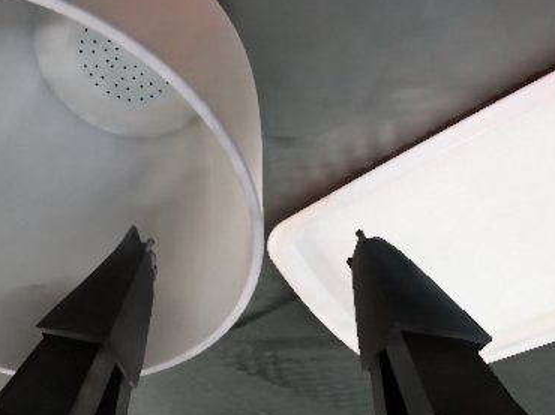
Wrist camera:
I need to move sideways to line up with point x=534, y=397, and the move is 0.175 m right.
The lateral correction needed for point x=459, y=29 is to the right.
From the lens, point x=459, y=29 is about 0.202 m away.
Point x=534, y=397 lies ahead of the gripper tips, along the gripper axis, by 0.103 m.
